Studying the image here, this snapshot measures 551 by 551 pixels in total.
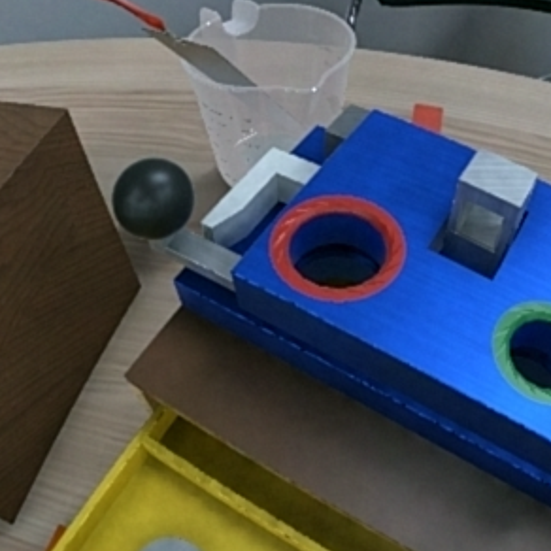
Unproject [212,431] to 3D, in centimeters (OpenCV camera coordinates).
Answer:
(-1.7, 4.1, 15.3)

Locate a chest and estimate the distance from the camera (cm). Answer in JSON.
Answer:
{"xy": [57, 289], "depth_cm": 25.0}

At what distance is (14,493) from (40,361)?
6.4cm

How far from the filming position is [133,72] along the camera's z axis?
0.45 meters

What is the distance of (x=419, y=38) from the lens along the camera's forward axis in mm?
1151

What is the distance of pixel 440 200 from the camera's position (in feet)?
0.50

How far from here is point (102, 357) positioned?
30.1 centimetres

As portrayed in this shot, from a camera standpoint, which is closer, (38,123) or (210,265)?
(210,265)

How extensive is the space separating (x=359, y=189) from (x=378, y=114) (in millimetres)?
33

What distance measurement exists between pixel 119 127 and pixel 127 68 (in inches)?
3.05

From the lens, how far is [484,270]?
0.15 metres

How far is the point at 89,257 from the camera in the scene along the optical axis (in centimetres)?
26.8

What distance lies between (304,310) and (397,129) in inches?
2.66

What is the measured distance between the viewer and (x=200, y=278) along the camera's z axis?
0.550ft

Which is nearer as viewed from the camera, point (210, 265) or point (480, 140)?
point (210, 265)

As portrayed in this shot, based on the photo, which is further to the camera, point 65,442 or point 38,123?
point 65,442

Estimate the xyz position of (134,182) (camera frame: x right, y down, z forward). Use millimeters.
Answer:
(-34, -24, 144)

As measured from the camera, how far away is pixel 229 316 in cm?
16.3

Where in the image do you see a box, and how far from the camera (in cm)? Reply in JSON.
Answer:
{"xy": [484, 368], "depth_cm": 12.3}
